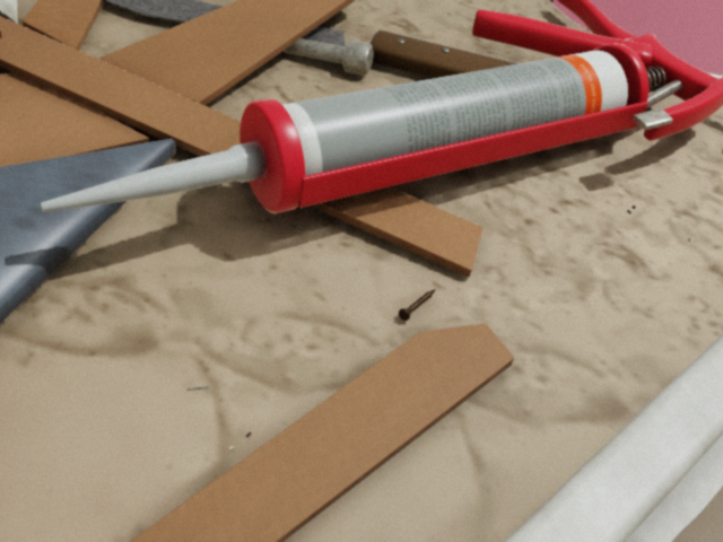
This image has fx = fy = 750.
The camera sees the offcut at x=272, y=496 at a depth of 0.282 meters.
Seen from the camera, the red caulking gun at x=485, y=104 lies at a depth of 0.396 meters.
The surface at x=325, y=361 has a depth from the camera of 0.335 meters.
